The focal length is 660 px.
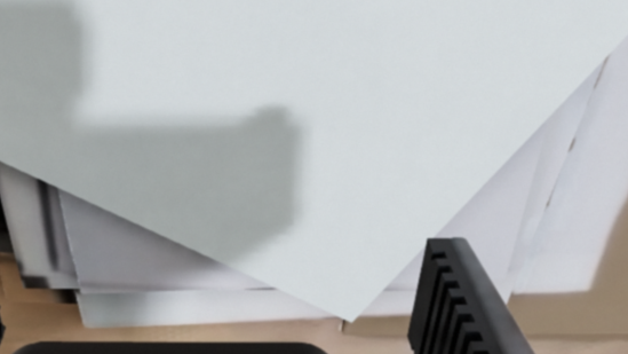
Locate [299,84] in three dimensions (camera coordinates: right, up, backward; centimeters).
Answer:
(-0.5, 2.8, -20.3)

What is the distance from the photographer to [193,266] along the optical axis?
240 mm

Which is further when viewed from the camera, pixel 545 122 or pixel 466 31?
pixel 545 122

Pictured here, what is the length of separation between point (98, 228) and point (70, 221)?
0.010 metres

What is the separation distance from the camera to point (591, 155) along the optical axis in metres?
0.286

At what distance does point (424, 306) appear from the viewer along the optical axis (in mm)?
122

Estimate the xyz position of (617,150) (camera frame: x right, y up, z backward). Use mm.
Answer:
(121, 10, -286)

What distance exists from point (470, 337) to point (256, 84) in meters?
0.120

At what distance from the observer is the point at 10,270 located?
0.274 metres

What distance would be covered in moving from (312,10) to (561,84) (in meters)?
0.080

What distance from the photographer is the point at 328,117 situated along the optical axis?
21.0cm

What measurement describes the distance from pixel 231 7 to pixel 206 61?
1.7 cm

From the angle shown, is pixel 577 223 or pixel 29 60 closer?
pixel 29 60

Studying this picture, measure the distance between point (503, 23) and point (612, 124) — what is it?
0.338 feet

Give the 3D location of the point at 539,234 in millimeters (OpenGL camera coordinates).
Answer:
(98, -26, -305)

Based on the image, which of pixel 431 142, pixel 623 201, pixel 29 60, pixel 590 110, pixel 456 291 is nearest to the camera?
pixel 456 291

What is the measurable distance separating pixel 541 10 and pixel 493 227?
0.078 meters

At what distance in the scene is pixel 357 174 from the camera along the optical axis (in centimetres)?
22.2

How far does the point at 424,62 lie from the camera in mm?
204

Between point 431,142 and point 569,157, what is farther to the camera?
point 569,157

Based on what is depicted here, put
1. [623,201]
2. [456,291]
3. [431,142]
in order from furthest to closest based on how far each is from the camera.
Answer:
[623,201]
[431,142]
[456,291]

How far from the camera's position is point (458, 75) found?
0.208m

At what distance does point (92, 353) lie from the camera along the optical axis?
0.042 m
